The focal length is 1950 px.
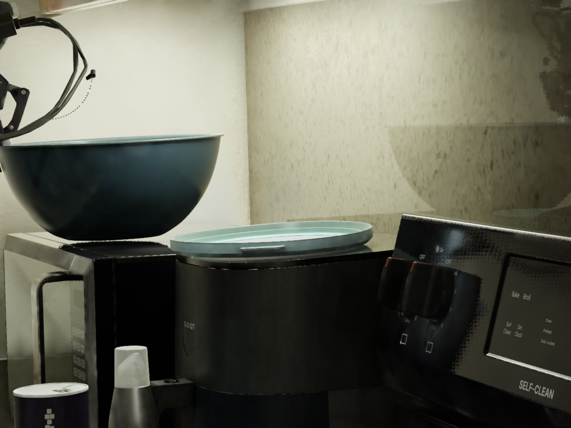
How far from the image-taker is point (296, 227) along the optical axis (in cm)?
222.7

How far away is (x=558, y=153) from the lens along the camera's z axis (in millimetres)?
1882

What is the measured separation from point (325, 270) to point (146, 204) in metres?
0.451

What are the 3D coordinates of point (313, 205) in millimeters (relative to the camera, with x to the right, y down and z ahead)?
(38, -11, 2577)

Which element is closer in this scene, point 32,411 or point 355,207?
point 32,411

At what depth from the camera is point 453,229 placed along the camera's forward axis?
186.1cm

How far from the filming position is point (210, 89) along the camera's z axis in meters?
2.820

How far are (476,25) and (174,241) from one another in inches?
15.53

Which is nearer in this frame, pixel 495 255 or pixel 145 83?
pixel 495 255

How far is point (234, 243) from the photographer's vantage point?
6.636 feet

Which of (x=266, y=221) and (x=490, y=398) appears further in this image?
(x=266, y=221)

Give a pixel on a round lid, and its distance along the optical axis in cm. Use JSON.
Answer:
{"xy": [287, 235], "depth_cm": 221.6}

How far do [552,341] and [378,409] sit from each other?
1.455 feet

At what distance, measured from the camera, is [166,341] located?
228.6 cm

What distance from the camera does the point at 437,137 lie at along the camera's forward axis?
216.5 cm

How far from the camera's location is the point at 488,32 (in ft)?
6.636

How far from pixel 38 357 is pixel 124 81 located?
22.55 inches

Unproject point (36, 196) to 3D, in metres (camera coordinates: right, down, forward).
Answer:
(-0.309, -0.022, 2.415)

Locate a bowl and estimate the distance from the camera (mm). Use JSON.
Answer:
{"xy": [54, 190], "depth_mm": 2394}
